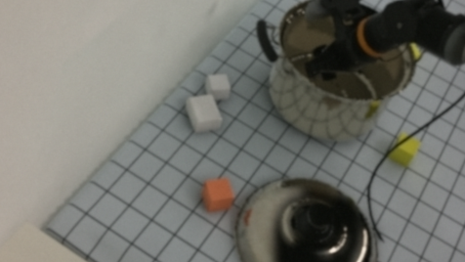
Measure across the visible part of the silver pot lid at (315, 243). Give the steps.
Actual size: about 19.8 cm
Edge pixels: (235, 243), (377, 243)
Size in pixels = 377 - 235 = 142 px
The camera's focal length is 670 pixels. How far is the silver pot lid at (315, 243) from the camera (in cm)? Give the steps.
Distance from the camera = focal length * actual size / size in pixels = 670 * 19.8 / 142 = 93.4 cm
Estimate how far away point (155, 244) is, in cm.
90.1
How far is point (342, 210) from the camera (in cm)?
94.5
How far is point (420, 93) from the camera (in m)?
1.179
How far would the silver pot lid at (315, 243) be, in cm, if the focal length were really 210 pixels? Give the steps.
Distance from the camera = focal length * actual size / size in pixels = 210 * 19.8 / 142 = 29.3 cm
